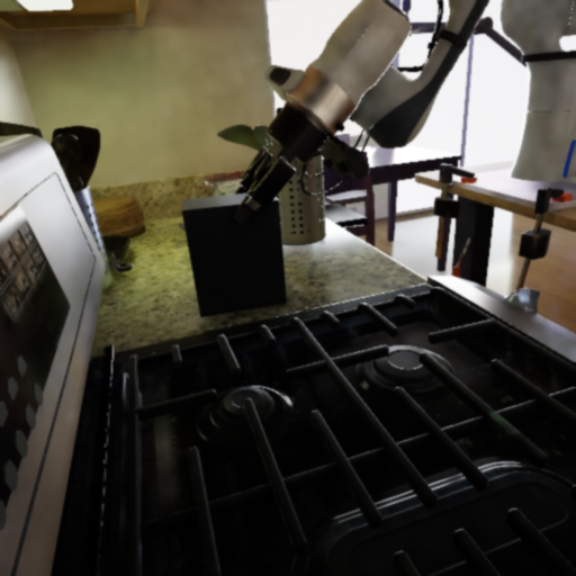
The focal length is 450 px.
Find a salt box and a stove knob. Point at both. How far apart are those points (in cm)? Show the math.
Salt box: pixel (252, 252), depth ≈ 65.1 cm
Stove knob: pixel (525, 303), depth ≈ 60.8 cm
Offset across the image ≈ 38.3 cm
Depth offset = 65.1 - 60.8 = 4.3 cm
Distance = sqrt(offset across the image^2 + depth offset^2) = sqrt(38.3^2 + 4.3^2) = 38.5 cm
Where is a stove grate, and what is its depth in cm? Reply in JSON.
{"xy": [531, 538], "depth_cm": 29.4}
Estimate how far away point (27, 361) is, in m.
0.23
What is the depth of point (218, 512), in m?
0.35
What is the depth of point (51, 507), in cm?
21.0
